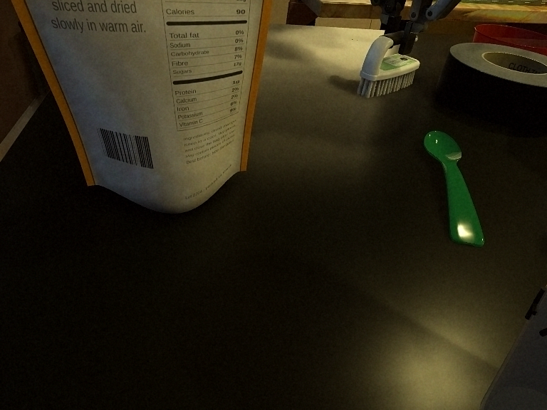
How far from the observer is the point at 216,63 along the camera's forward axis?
0.227 meters

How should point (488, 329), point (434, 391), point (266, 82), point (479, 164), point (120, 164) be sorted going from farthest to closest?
point (266, 82), point (479, 164), point (120, 164), point (488, 329), point (434, 391)

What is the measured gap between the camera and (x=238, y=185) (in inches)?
12.13

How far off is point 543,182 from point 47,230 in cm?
40.4

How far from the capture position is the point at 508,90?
42.2 centimetres

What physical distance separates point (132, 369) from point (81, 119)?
145mm

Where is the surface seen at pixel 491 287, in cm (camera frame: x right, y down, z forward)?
(13.8, 5.2, 24.8)

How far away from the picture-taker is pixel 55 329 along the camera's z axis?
0.197 meters

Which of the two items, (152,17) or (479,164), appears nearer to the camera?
(152,17)

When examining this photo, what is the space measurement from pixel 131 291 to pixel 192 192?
7.6 cm

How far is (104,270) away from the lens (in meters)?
0.229

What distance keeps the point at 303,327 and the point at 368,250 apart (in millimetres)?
79

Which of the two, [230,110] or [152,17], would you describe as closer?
[152,17]

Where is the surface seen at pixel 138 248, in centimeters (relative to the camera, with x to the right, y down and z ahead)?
(-8.4, 2.7, 24.5)

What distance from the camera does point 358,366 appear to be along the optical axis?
0.197 m

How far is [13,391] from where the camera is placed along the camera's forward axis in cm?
17.2

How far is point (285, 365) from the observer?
19.4cm
